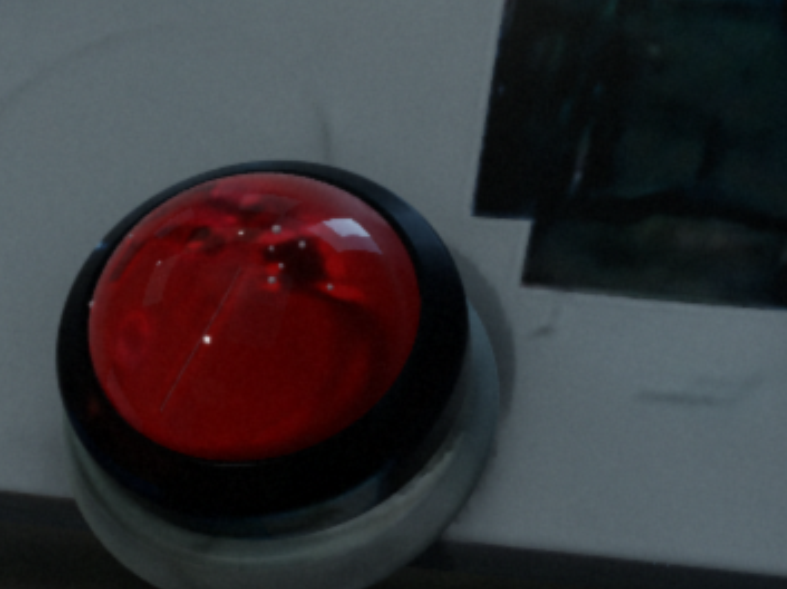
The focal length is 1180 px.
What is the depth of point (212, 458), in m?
0.273
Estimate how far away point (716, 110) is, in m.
0.365
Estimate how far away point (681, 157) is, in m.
0.358
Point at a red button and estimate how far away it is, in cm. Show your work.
Pixel: (331, 402)
Edge pixels: (67, 477), (465, 298)
Span in pixels = √((465 - 67)² + (477 - 298)²) = 436 px
Physical span ≈ 11.0 cm
Distance = focal length × physical span / span in pixels = 1180 × 11.0 / 436 = 29.8 cm
